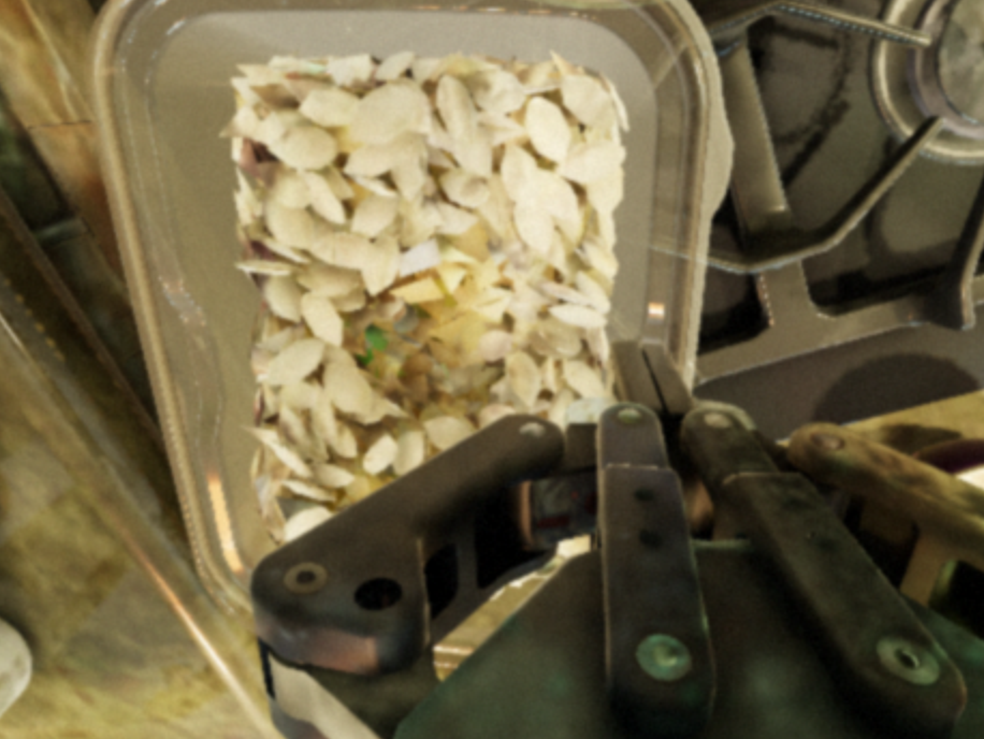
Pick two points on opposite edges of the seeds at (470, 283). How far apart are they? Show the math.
True size ≈ 9.7 cm
Opposite edges: (262, 300), (616, 272)
Size in pixels = √((616 − 262)² + (300 − 272)²) = 355 px
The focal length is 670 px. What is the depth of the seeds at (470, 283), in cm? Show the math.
Depth = focal length × true size ÷ size in pixels = 670 × 9.7 ÷ 355 = 18.3 cm
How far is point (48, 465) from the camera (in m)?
0.240
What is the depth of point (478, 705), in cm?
7.3
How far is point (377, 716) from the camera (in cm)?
7.8
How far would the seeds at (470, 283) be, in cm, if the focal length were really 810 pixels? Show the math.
Depth = focal length × true size ÷ size in pixels = 810 × 9.7 ÷ 355 = 22.1 cm
